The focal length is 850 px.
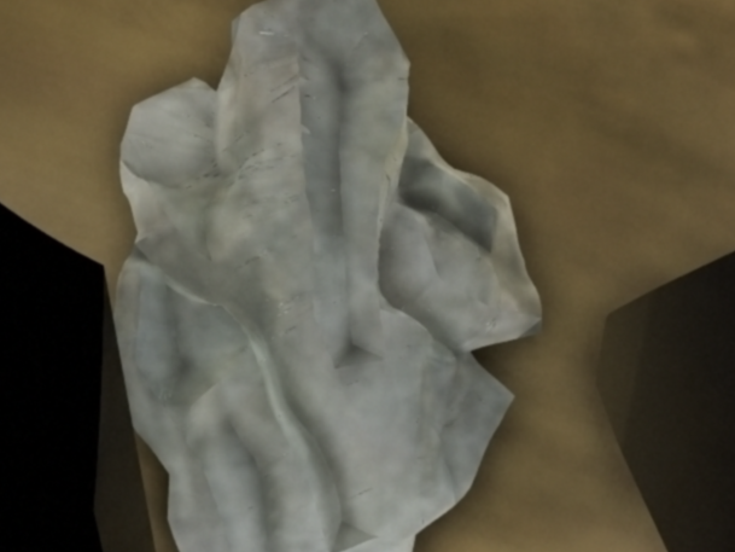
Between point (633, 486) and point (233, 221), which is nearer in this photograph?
point (233, 221)

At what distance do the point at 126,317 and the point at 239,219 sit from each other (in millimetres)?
19

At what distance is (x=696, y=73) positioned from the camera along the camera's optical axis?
0.460 ft

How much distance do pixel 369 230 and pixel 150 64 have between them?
0.07 m

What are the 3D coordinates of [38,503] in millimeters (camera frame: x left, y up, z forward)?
(6, -4, 16)

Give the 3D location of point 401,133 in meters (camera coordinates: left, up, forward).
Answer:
(-0.004, 0.015, 0.090)

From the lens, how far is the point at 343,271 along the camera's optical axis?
0.322 feet

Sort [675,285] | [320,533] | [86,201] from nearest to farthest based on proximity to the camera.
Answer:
1. [675,285]
2. [320,533]
3. [86,201]

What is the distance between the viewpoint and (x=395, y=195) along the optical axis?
107 mm

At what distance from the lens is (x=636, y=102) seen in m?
0.14

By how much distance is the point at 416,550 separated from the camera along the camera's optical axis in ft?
0.41

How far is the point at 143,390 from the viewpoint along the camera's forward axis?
10.4 centimetres

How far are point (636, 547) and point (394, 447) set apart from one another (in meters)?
0.05

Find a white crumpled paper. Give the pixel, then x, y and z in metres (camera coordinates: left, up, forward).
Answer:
(276, 285), at (0.011, -0.001, 0.102)

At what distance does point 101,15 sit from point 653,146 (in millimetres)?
93

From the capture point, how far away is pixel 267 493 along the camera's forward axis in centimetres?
11.1

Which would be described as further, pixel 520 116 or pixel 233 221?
pixel 520 116

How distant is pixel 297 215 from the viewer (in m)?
0.10
